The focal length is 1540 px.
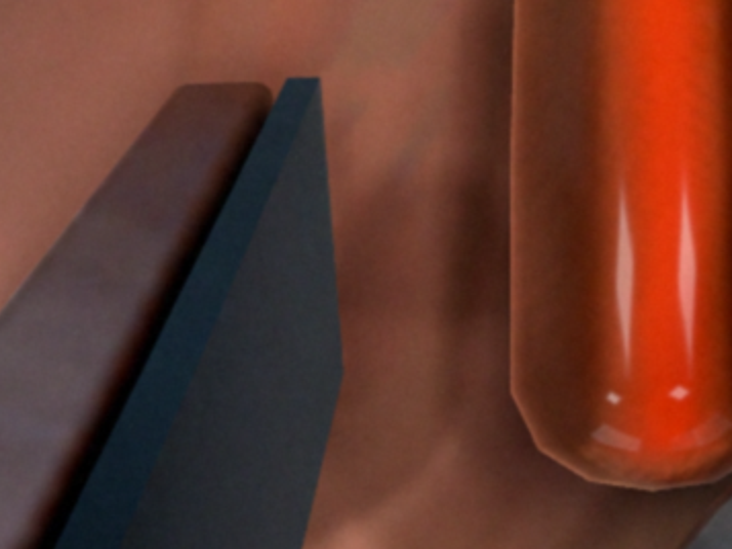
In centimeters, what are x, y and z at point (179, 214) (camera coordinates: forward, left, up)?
(7.5, 0.9, 0.3)

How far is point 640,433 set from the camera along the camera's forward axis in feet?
0.294

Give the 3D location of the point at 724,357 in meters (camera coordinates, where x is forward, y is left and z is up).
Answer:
(0.089, -0.021, -0.005)

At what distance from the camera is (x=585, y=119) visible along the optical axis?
0.093m

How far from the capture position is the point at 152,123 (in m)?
0.088

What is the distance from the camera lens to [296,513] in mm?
82

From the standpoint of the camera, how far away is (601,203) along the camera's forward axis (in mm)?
91

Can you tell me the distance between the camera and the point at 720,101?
3.60 inches

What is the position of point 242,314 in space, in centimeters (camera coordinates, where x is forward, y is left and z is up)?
(6.9, 0.5, -0.2)

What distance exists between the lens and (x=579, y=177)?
92 mm

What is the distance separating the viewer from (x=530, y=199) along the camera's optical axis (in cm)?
9.5

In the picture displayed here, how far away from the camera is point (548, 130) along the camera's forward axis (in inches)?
3.72
